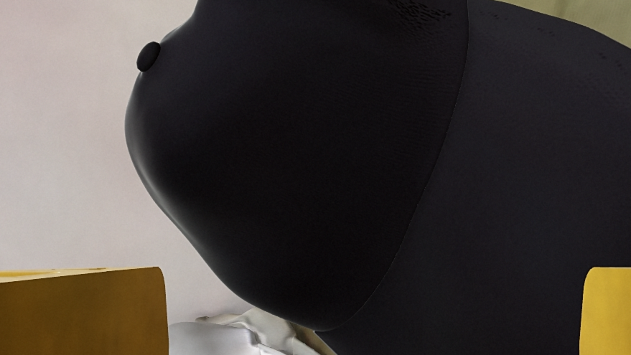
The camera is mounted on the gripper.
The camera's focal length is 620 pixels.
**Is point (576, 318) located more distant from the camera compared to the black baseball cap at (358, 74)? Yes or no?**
no

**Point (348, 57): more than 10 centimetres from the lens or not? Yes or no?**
yes

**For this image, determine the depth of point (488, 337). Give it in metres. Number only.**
0.202

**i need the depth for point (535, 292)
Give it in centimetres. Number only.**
18.6

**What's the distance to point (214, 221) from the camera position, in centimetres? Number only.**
26.5

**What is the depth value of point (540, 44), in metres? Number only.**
0.220

